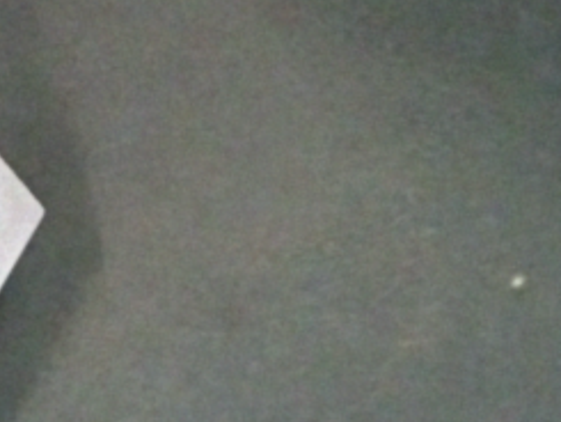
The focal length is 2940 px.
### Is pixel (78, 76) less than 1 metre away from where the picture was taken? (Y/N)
Y

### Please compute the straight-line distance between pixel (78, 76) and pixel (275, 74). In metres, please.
0.052

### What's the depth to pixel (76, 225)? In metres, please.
0.744

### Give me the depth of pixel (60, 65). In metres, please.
0.782

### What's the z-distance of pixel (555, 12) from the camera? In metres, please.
0.789

